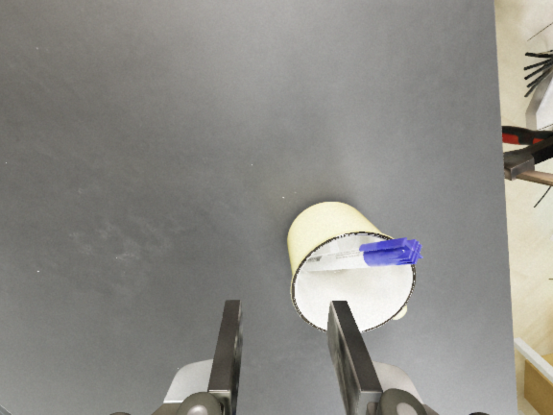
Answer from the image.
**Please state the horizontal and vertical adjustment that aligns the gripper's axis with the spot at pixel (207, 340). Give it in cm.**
8.3 centimeters to the left and 19.4 centimeters down

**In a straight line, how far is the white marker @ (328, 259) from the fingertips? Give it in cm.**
12.6 centimeters

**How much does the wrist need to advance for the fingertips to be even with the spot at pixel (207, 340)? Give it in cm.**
16.1 centimeters

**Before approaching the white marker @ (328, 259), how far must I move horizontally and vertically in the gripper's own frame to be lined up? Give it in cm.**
4.7 centimeters to the right and 4.1 centimeters down

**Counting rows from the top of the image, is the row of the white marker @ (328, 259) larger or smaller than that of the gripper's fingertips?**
smaller

